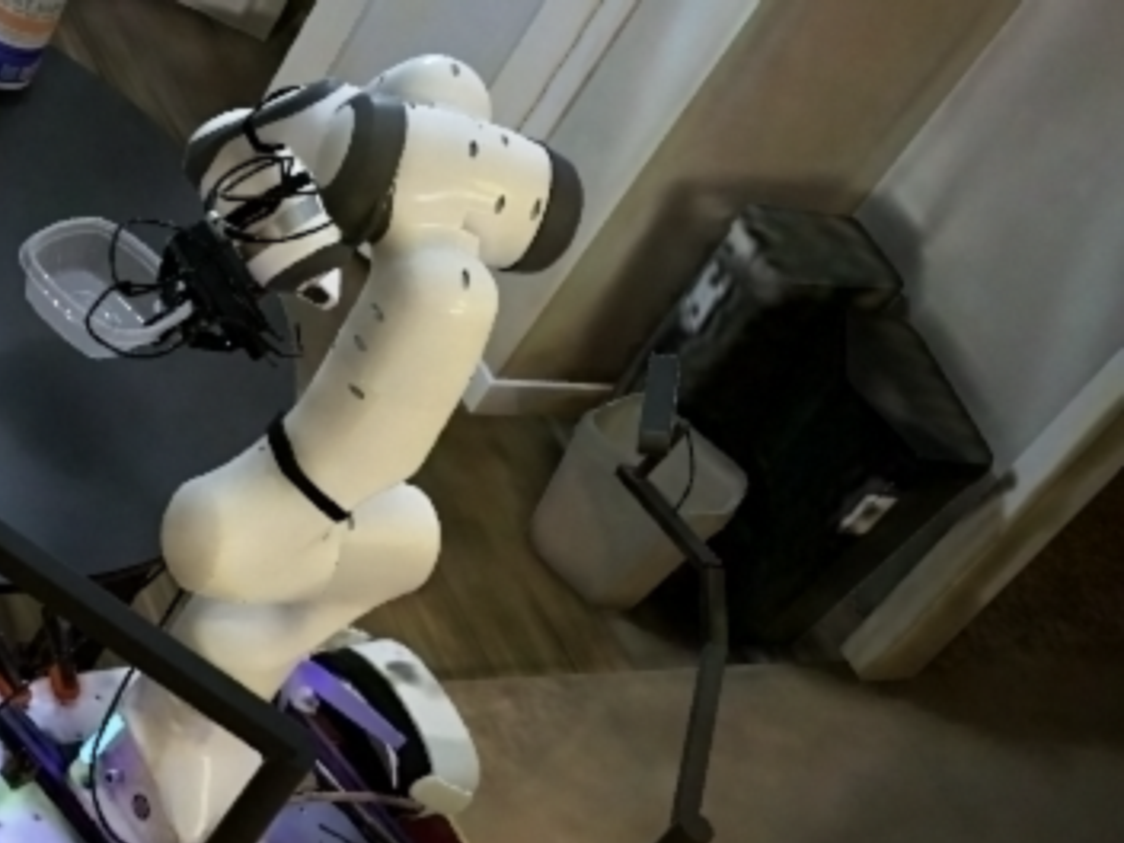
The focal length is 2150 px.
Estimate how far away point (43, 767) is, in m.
1.964
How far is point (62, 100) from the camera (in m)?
2.757
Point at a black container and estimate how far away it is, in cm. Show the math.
Position in the image: (873, 426)
Edges: (766, 418), (890, 558)
Span in the image = sqrt((890 - 766)^2 + (558 - 418)^2) = 187 px
True span ≈ 34.0 cm
Distance from the camera = focal length * true span / span in the image = 2150 * 34.0 / 187 = 390.9 cm
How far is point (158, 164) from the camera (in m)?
2.754
